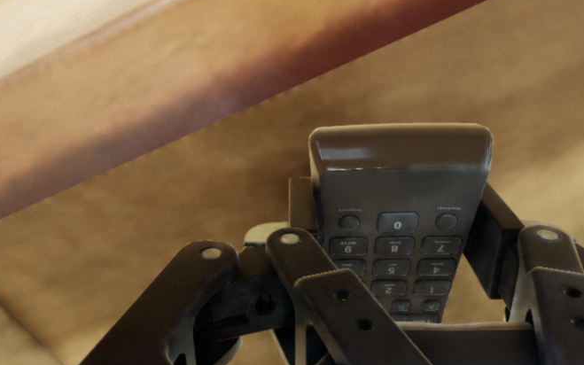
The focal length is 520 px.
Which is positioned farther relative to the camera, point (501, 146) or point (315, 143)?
point (501, 146)

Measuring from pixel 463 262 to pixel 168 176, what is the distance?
0.427 feet

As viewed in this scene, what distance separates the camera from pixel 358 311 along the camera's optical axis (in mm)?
91

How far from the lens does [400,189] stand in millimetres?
137

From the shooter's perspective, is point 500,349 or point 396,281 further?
point 396,281

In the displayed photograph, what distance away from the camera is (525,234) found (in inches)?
4.92

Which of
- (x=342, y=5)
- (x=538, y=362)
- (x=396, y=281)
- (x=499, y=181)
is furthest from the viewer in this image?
(x=499, y=181)

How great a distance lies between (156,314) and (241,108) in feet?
0.218

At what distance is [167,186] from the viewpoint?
201mm

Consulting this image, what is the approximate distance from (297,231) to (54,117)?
0.088 meters

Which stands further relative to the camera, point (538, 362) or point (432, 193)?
point (432, 193)

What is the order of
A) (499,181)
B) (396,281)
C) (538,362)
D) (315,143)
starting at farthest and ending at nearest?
(499,181) → (396,281) → (315,143) → (538,362)

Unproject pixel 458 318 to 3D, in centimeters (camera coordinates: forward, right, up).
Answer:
(24.6, 7.8, -6.4)

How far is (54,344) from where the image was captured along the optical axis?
24.0cm

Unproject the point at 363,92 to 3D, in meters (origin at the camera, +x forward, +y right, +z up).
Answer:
(0.186, 0.025, 0.032)

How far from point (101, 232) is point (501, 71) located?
0.535 feet

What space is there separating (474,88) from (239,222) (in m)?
0.102

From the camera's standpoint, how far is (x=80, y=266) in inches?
8.58

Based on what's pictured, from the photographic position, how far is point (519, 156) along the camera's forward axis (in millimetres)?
203

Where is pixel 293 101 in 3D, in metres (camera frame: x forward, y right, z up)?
(0.186, 0.001, 0.029)

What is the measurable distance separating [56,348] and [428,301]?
0.176 m

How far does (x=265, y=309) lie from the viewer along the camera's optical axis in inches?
4.88

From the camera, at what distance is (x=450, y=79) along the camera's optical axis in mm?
186
